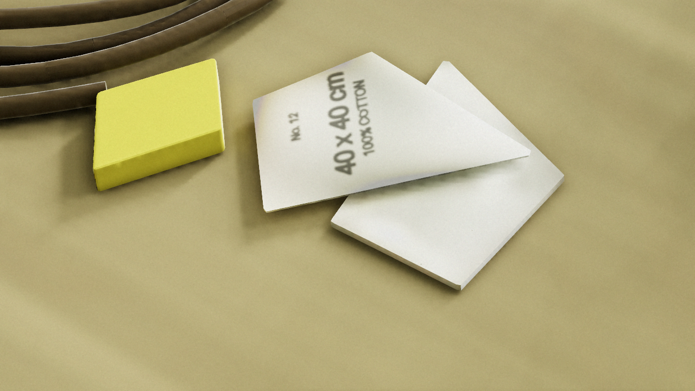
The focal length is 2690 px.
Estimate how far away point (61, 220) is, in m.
0.694
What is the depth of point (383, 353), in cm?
65.9
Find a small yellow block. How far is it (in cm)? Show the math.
Position in the image: (129, 121)
Opposite edges: (94, 143), (221, 105)
Span in the image = √((221 − 94)² + (143 − 105)²) = 133 px
Real span ≈ 3.5 cm
Depth = focal length × real span ÷ span in the image = 2690 × 3.5 ÷ 133 = 70.8 cm
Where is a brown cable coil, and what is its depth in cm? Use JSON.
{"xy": [179, 31], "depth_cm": 72.1}
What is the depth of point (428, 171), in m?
0.689
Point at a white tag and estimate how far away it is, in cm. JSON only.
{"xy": [421, 205], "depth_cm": 68.5}
